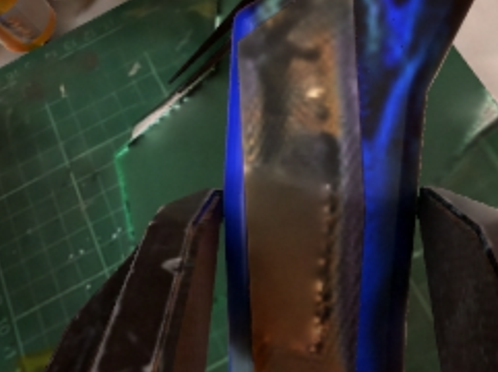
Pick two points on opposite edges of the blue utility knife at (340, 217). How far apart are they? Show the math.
Physical span ≈ 3.4 cm
Opposite edges: (223, 198), (415, 229)
Apparent span = sqrt((415 - 223)^2 + (229 - 198)^2) = 194 px
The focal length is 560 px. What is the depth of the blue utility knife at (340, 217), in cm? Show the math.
Depth = focal length * physical span / apparent span = 560 * 3.4 / 194 = 9.8 cm
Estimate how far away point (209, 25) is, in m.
0.252
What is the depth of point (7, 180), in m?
0.241
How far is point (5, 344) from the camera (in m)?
0.215
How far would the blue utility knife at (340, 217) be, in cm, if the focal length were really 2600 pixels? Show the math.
Depth = focal length * physical span / apparent span = 2600 * 3.4 / 194 = 45.6 cm
